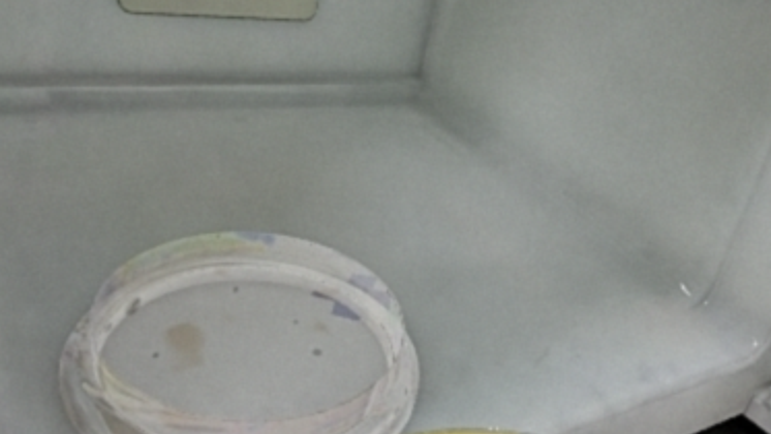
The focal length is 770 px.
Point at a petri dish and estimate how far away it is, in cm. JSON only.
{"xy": [309, 315], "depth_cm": 25.2}
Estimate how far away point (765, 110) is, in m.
0.292
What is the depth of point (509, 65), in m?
0.413
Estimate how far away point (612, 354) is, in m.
0.283
